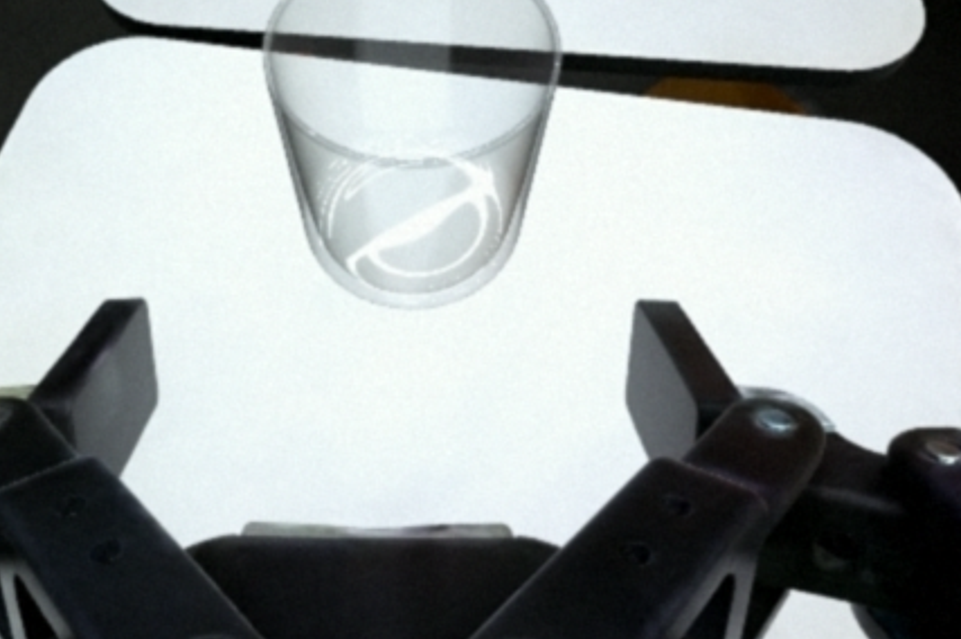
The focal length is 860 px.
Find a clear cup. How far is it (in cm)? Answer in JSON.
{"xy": [365, 75], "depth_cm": 29.4}
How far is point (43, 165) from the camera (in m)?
0.324
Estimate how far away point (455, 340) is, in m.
0.289
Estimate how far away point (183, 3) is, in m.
0.364
